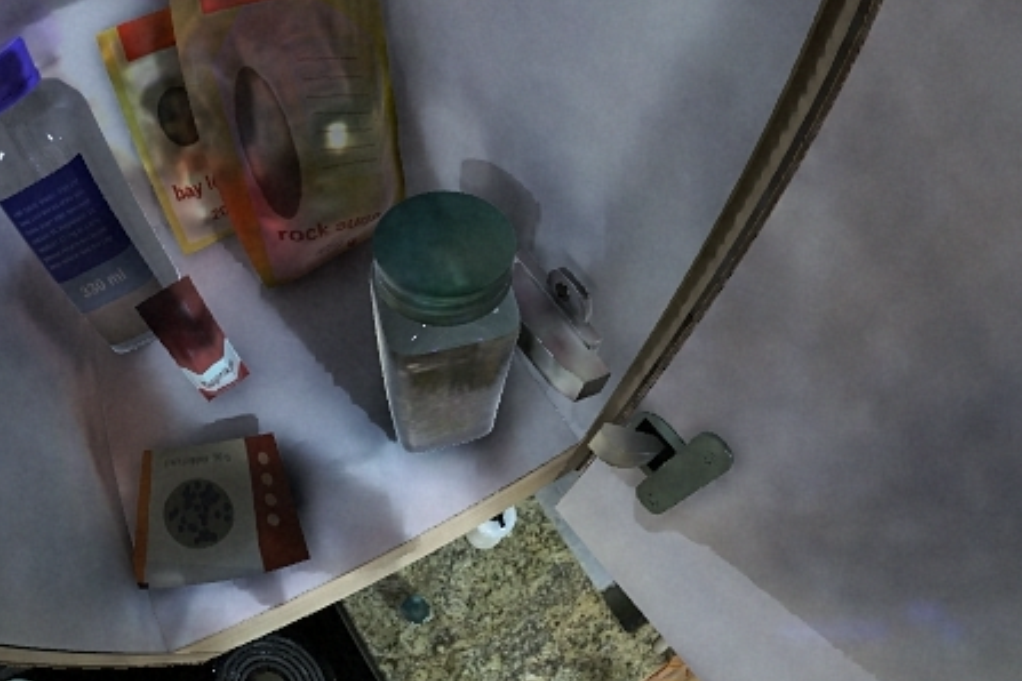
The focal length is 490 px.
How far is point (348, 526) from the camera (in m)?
0.207
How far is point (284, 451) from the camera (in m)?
0.223
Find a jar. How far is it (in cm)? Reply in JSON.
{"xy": [456, 252], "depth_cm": 13.7}
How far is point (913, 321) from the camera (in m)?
0.065
